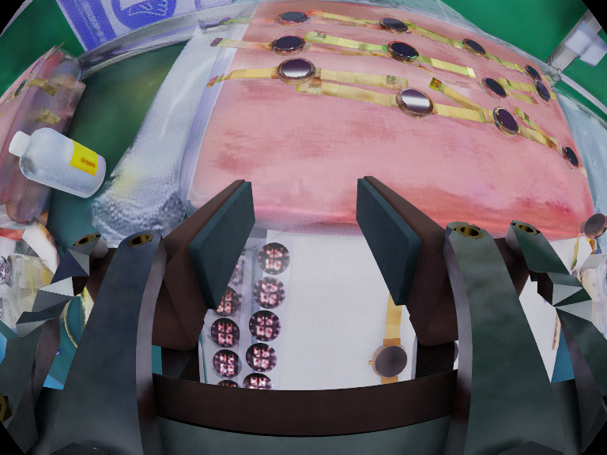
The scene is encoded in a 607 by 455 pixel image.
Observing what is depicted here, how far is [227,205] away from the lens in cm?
7.6

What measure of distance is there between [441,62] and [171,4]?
0.438m

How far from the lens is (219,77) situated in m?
0.229

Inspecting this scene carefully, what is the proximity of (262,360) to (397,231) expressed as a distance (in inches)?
8.67

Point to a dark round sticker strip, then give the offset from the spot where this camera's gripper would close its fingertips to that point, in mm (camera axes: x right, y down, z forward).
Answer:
[257, 355], offset (-47, 142, 113)

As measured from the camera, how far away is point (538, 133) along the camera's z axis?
0.198 meters

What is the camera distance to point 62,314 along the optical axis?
0.225 m

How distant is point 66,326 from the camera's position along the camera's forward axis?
0.228 meters

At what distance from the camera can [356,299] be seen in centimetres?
23.5

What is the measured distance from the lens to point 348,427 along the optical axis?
0.017m

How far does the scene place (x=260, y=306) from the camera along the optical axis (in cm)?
23.4

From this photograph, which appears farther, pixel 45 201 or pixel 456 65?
pixel 45 201

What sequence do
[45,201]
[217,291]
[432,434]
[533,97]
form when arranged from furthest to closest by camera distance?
[45,201] > [533,97] > [217,291] > [432,434]

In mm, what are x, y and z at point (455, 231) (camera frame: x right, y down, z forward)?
(29, 1, 41)

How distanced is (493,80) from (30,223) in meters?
0.715

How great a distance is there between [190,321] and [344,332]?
0.208 meters

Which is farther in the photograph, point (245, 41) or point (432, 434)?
point (245, 41)

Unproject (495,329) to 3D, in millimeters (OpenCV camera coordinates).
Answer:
(20, 11, 19)

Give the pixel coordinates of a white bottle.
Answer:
(61, 169)

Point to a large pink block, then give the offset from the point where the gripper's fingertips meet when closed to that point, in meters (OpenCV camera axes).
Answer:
(341,221), offset (0.030, 0.008, 0.091)
